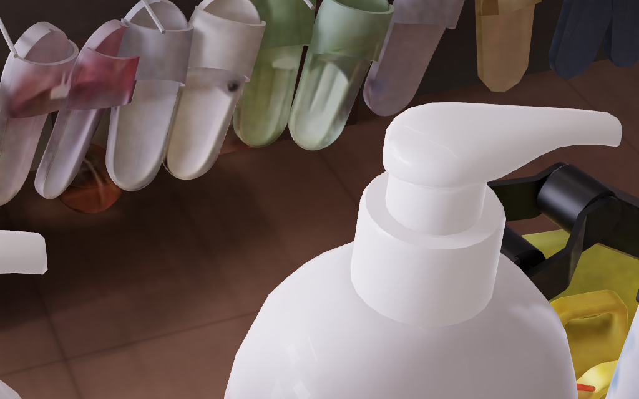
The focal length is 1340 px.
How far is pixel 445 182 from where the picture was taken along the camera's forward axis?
0.281 metres

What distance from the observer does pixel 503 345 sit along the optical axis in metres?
0.306

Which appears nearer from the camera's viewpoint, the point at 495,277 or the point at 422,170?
the point at 422,170

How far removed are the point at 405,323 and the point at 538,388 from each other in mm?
37

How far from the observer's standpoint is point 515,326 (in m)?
0.310

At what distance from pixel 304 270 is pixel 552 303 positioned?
0.967 meters

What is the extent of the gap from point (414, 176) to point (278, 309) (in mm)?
57

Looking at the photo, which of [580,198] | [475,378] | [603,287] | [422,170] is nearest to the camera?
[422,170]

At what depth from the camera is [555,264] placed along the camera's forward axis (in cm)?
83.6

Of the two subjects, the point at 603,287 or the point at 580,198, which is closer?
the point at 580,198

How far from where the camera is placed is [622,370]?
1.337 ft

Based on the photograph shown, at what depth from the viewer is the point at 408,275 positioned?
0.962 feet

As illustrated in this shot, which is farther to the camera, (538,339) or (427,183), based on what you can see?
(538,339)

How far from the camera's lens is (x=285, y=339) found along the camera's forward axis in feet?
1.024

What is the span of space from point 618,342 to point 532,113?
1026 millimetres

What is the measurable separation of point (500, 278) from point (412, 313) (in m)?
0.029

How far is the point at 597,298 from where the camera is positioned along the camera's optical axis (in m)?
1.264

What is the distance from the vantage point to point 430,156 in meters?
0.281

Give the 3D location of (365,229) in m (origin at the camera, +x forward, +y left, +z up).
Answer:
(0.297, -0.010, -0.007)

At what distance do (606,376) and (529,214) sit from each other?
330 millimetres

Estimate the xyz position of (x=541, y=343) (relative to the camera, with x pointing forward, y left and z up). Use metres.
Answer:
(0.314, -0.052, -0.034)

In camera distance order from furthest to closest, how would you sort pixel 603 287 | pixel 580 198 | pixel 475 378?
pixel 603 287
pixel 580 198
pixel 475 378

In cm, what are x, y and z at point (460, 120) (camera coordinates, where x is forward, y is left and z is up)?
(28.9, -3.0, 1.7)
